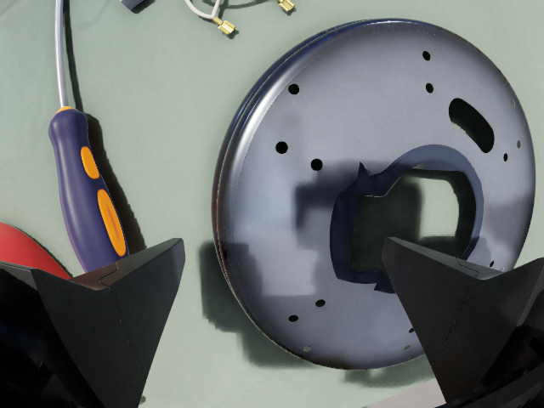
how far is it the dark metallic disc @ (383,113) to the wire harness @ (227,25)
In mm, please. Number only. 96
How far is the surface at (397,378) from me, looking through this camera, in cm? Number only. 20.3
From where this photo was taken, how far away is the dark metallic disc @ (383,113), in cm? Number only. 11.5
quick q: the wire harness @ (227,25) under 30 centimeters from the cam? Yes.
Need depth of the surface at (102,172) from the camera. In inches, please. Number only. 5.7
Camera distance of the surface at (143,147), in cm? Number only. 14.3
